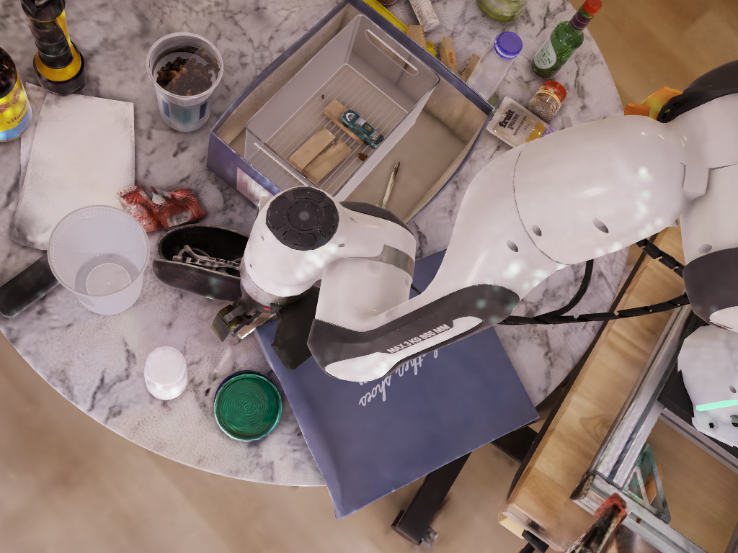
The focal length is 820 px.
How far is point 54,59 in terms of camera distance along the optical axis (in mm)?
1092

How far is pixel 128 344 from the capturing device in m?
1.082

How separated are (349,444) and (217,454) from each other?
17.1 centimetres

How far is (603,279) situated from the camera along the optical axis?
4.149ft

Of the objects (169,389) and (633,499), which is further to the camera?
(633,499)

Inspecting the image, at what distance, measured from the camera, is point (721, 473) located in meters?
1.151

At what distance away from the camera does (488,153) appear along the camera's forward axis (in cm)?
129.0

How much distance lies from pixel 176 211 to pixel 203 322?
6.36 inches

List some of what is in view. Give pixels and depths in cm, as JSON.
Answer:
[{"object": "small white tube", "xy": [420, 11], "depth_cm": 131.5}, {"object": "translucent plastic deli cup", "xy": [109, 240], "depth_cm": 107.5}]

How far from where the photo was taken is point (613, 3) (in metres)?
2.415

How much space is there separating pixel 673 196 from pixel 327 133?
693 mm

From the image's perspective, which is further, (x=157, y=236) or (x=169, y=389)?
(x=157, y=236)

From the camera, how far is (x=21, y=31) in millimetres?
1186

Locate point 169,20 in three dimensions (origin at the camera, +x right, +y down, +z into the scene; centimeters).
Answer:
(-30.2, -38.7, 124.2)

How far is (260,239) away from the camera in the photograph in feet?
2.687

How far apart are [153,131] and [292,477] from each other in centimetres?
52.7

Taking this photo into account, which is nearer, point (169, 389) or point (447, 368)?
point (169, 389)

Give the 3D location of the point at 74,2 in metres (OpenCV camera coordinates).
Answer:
(-0.436, -0.406, 1.218)
